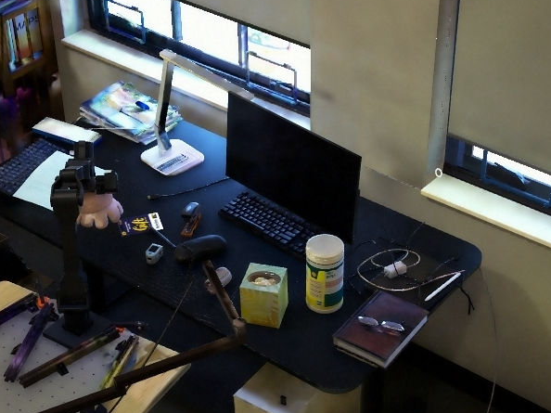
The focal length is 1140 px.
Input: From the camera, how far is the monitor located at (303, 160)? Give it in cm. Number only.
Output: 342
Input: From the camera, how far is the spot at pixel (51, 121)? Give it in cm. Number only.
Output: 415
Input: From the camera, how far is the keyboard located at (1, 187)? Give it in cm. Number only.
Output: 377
